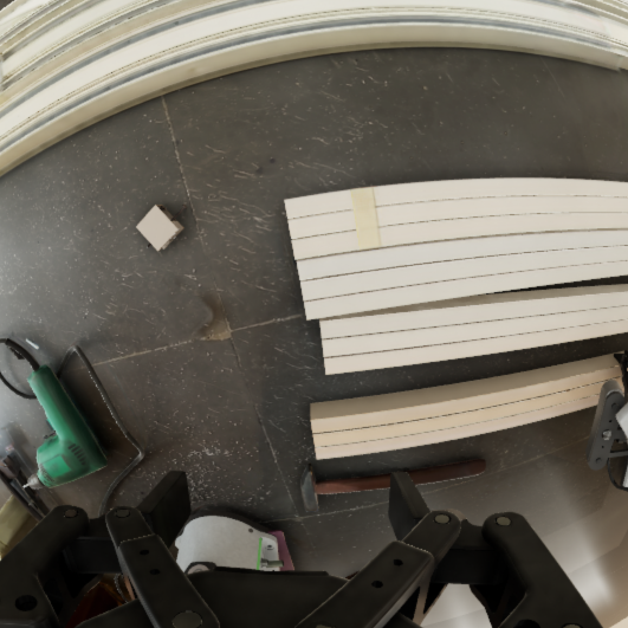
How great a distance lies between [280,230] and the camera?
0.405 m

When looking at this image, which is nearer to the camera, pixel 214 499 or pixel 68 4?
pixel 68 4

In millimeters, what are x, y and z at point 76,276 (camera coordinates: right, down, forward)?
(-318, -56, 412)

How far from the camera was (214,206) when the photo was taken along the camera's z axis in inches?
15.55

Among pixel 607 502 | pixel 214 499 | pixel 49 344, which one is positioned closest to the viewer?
pixel 49 344

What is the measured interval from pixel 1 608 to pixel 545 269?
50.5 centimetres

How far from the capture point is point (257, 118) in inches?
14.44

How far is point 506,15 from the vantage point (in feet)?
0.924

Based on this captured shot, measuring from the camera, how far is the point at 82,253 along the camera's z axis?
0.404 meters

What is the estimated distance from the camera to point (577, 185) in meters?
0.348

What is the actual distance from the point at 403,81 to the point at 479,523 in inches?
28.69

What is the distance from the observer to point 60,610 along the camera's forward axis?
0.058 metres

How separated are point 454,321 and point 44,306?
0.553 metres

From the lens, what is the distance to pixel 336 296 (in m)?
0.391

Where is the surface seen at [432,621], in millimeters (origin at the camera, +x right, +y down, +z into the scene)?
(331, 820, 687)

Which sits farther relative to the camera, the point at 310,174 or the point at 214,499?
the point at 214,499

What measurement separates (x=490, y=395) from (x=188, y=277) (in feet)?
1.348
